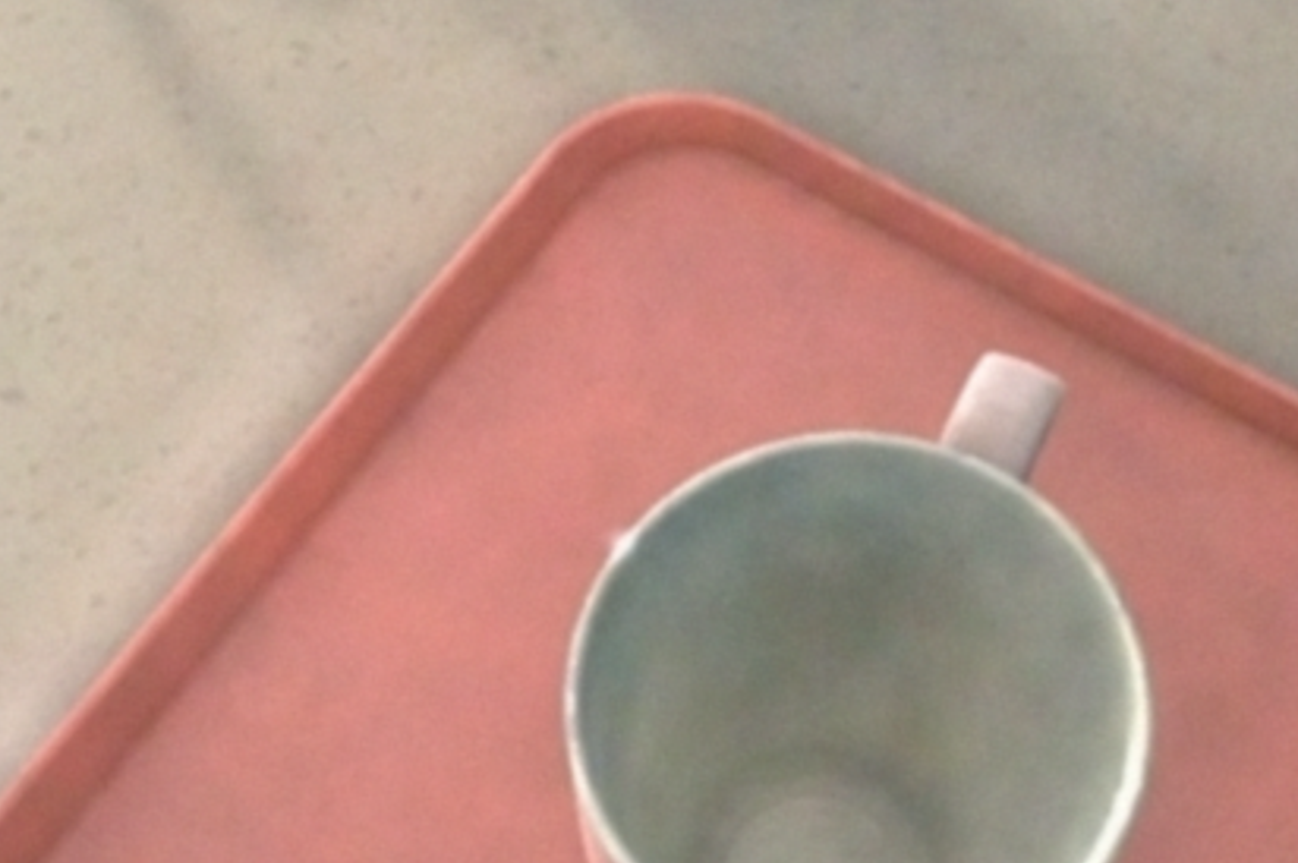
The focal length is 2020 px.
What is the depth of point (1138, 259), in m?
0.45
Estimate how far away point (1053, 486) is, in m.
0.41
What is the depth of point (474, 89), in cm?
44.5
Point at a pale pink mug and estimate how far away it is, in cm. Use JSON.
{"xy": [849, 820], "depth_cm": 36.5}
